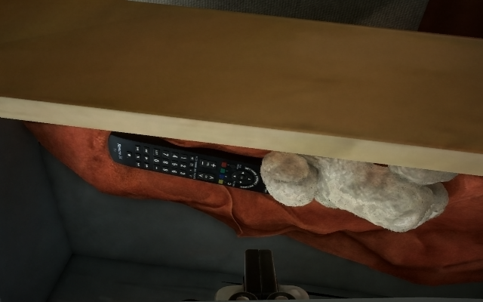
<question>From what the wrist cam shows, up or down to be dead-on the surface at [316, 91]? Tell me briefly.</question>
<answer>I'd say up.</answer>
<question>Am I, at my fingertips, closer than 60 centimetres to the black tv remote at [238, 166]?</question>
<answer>Yes.</answer>
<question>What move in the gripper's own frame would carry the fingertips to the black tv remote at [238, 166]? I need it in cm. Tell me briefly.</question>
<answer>It's 1.2 centimetres left, 3.4 centimetres down and 26.6 centimetres forward.</answer>
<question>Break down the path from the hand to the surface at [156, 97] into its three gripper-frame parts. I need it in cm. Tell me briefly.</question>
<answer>It's 6.6 centimetres left, 6.9 centimetres up and 10.0 centimetres forward.</answer>
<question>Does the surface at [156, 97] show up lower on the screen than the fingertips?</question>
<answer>No.</answer>
